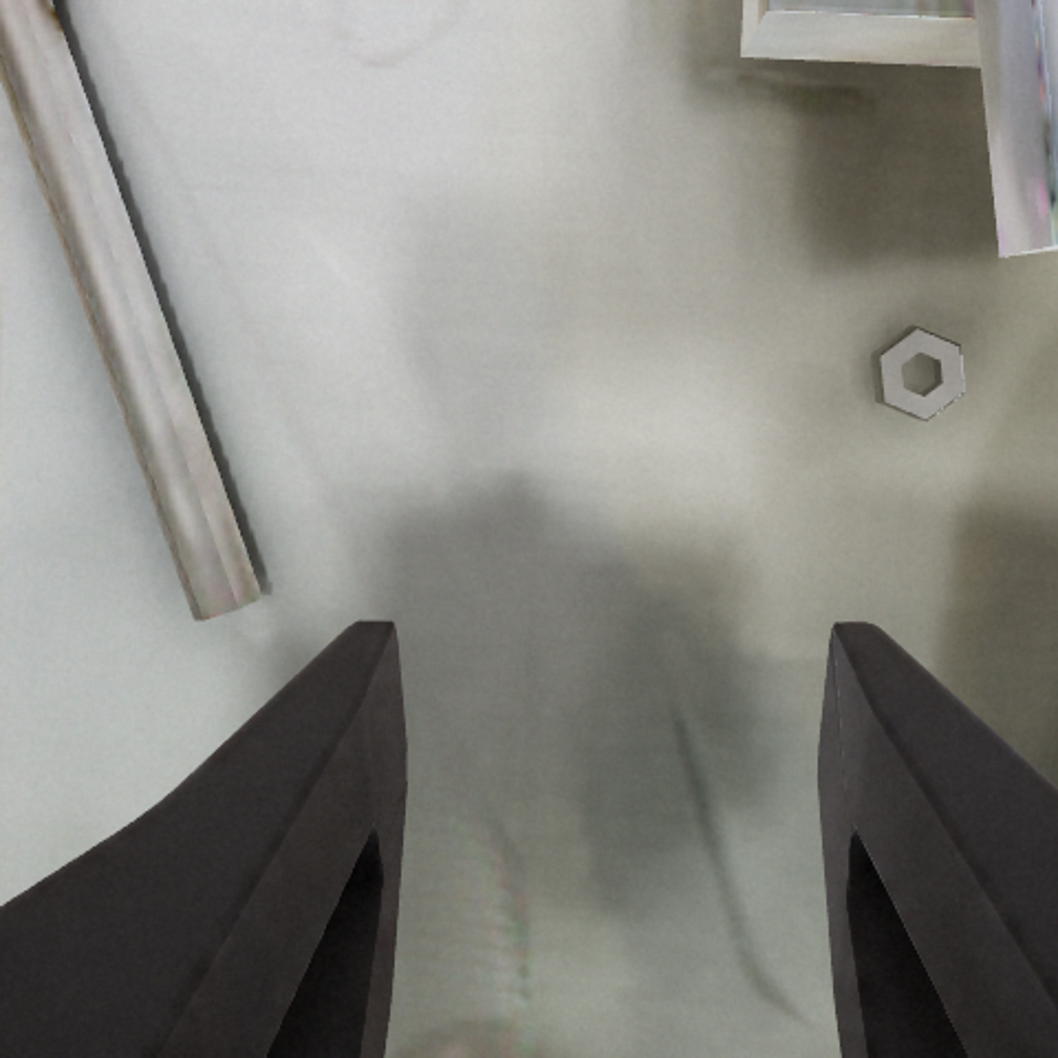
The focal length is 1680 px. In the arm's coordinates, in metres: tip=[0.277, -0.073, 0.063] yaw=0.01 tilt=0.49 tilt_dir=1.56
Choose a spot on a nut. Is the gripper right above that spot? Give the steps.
Nut: pixel (887, 364)
Where the gripper would land: (603, 559)
Gap right in the picture ≈ 0.030 m
Gap up in the picture ≈ 0.021 m
Picture right, in the arm's axes = (cos(yaw), sin(yaw)) = (cos(0.01), sin(0.01)) = (1.000, 0.010)
Picture up, in the arm's axes = (-sin(yaw), cos(yaw)) = (-0.010, 1.000)
Move = gap right × picture right + gap up × picture up = 0.030 × (1.000, 0.010) + 0.021 × (-0.010, 1.000) = (0.030, 0.021) m
New position = tip + move = (0.277, -0.073) + (0.030, 0.021) = (0.307, -0.052) m
Distance to move = √(0.030² + 0.021²) = 0.037 m
Lined up (within 0.02 m)? 0.037 ≥ 0.02, so no
